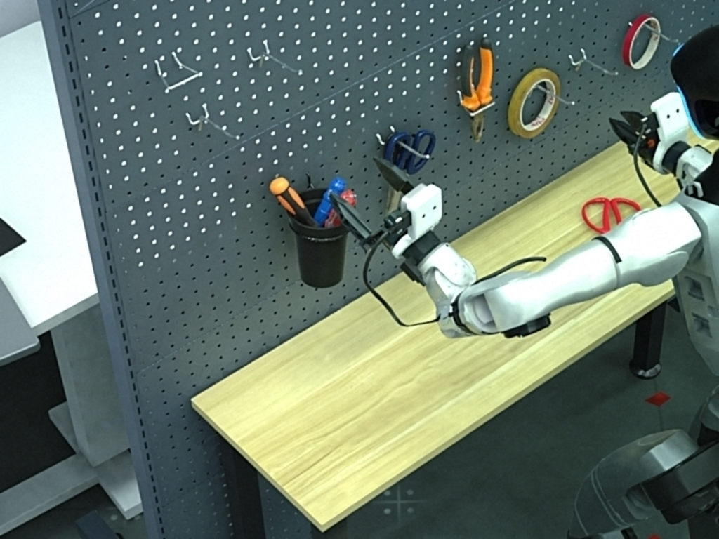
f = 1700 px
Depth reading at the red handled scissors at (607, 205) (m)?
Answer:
2.69 metres.
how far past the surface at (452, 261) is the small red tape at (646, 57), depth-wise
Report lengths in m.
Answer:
0.58 metres.
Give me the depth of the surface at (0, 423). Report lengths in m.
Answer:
3.25 metres.
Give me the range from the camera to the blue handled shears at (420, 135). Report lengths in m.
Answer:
2.41 metres.
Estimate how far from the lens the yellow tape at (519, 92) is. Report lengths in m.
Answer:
2.53 metres.
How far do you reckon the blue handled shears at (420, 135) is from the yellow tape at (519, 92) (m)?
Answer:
0.21 metres.
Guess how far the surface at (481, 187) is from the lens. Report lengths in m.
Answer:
2.63 metres.
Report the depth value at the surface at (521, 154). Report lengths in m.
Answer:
2.65 metres.
